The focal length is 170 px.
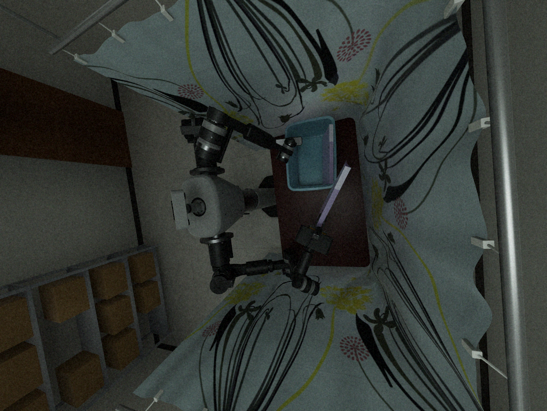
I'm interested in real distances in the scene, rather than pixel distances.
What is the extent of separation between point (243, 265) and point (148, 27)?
39.33 inches

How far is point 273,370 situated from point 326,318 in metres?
0.288

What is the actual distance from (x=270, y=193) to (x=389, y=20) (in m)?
1.209

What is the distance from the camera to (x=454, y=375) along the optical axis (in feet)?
1.114

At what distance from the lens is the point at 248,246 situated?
2.308 meters

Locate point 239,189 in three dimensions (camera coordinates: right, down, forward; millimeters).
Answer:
(-202, -96, 1014)

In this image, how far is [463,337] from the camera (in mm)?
285

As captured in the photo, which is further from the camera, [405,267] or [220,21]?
[405,267]

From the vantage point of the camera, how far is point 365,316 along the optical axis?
72.7 centimetres

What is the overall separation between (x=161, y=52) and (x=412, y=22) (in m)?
0.638

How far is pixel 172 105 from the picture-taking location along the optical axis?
78.7 cm

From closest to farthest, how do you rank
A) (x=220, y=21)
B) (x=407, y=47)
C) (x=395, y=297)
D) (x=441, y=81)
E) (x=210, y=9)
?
(x=441, y=81) → (x=407, y=47) → (x=210, y=9) → (x=220, y=21) → (x=395, y=297)

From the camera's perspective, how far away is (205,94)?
730 millimetres

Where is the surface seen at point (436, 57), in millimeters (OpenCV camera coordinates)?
(272, -246, 288)

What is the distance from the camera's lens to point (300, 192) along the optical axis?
1275 millimetres

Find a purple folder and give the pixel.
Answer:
(326, 156)

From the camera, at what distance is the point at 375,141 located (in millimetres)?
723
